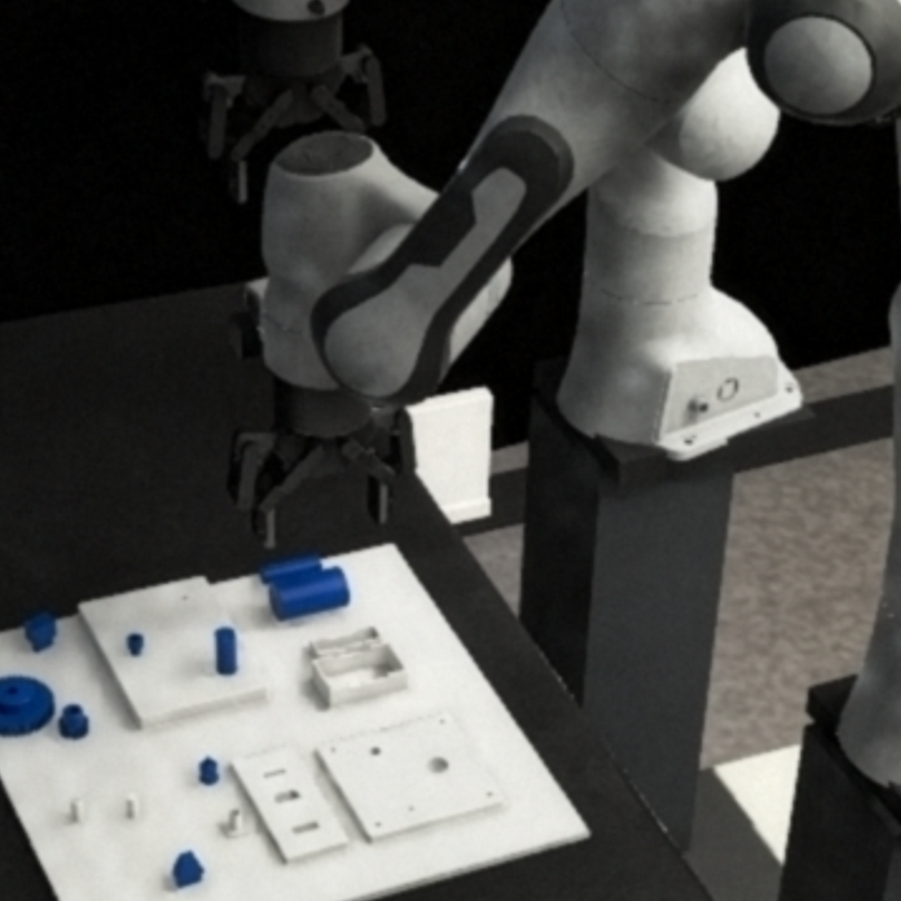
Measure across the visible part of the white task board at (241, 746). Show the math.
Actual size ≈ 38.2 cm
Edge pixels: (15, 811), (485, 677)
Size in pixels = √((485 - 15)² + (811 - 677)²) = 489 px
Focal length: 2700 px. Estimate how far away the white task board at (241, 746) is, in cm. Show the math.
Distance from the camera = focal length × actual size / size in pixels = 2700 × 38.2 / 489 = 210.9 cm
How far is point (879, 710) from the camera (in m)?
2.078
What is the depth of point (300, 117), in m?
2.069
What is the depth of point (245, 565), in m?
2.248
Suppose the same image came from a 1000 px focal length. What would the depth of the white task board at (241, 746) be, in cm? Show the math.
Distance from the camera = focal length × actual size / size in pixels = 1000 × 38.2 / 489 = 78.1 cm
